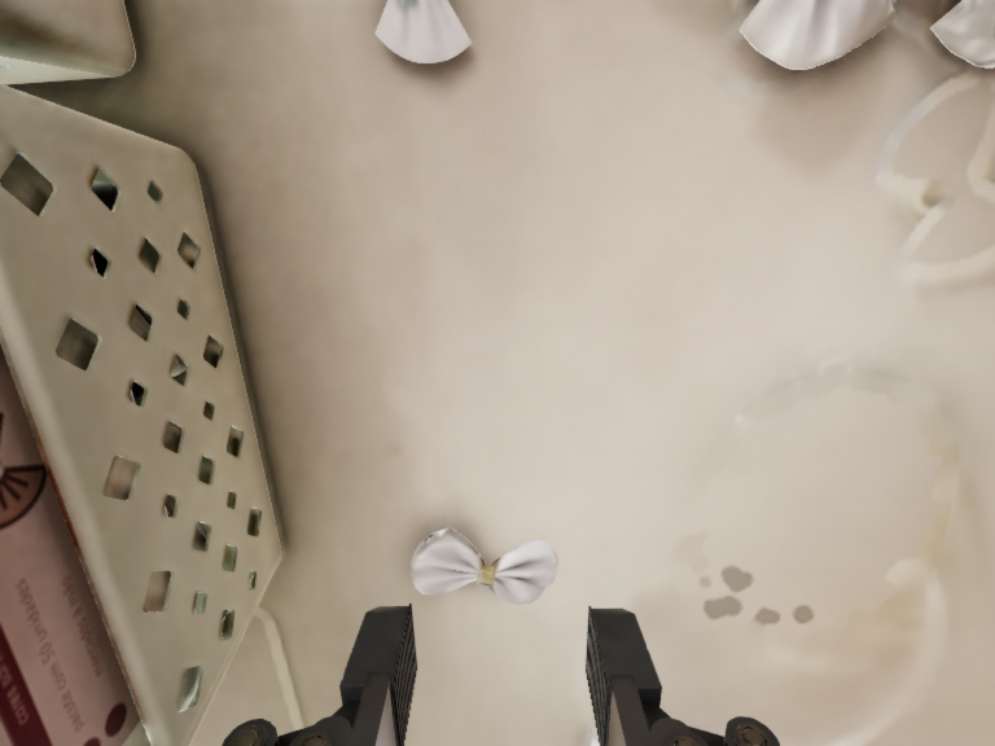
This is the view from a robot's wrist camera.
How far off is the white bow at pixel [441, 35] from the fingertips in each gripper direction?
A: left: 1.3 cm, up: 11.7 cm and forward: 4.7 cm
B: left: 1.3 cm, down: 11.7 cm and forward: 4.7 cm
A
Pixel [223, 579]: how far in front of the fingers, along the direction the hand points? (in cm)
1.6 cm.
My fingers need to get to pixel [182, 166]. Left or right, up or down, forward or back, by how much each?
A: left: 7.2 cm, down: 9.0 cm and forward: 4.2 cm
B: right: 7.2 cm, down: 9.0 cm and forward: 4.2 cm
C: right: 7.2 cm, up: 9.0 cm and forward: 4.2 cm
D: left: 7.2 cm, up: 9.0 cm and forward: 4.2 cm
D
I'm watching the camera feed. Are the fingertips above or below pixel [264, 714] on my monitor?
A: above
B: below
A
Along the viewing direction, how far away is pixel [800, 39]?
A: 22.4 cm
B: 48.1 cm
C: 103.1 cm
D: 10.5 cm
D
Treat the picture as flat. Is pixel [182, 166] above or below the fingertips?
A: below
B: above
B
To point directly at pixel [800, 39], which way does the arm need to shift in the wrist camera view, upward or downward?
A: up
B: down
A
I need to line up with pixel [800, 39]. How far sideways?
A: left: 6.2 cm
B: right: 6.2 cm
B
